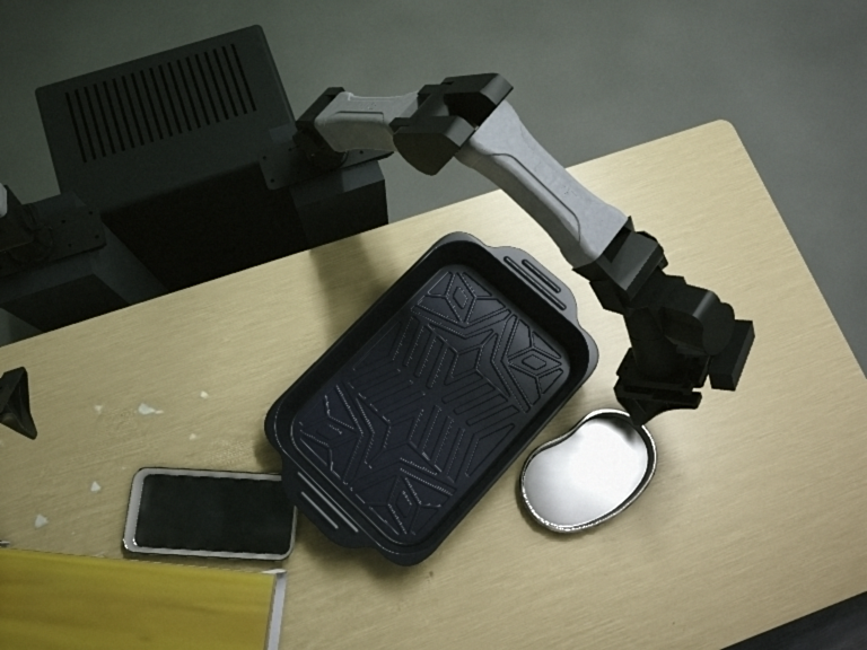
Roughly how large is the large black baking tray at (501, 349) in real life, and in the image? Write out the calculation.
True size: about 45.7 cm
Edges: (310, 520), (555, 275)
Size in pixels = sqrt((555 - 310)^2 + (520 - 275)^2) = 346 px
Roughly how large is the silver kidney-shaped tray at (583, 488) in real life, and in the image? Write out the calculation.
True size: about 19.6 cm
Edges: (529, 512), (650, 433)
Size in pixels = sqrt((650 - 529)^2 + (512 - 433)^2) = 145 px
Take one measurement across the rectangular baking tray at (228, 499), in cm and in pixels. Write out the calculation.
True size: about 22.0 cm
Edges: (127, 509), (296, 518)
Size in pixels = sqrt((296 - 127)^2 + (518 - 509)^2) = 169 px
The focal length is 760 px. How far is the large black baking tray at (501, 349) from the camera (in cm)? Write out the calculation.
Distance = focal length * true size / size in pixels = 760 * 45.7 / 346 = 100.4 cm
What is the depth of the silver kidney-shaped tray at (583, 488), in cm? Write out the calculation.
Distance = focal length * true size / size in pixels = 760 * 19.6 / 145 = 102.7 cm
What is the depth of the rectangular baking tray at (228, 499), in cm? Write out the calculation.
Distance = focal length * true size / size in pixels = 760 * 22.0 / 169 = 98.9 cm
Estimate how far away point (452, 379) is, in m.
1.057
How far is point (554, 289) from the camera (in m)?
1.037
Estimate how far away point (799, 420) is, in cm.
105.3
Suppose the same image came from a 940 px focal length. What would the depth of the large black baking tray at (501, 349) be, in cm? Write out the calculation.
Distance = focal length * true size / size in pixels = 940 * 45.7 / 346 = 124.2 cm
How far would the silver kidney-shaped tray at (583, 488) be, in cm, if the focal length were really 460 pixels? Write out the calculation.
Distance = focal length * true size / size in pixels = 460 * 19.6 / 145 = 62.2 cm
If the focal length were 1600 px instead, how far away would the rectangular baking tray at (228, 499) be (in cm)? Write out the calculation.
Distance = focal length * true size / size in pixels = 1600 * 22.0 / 169 = 208.3 cm
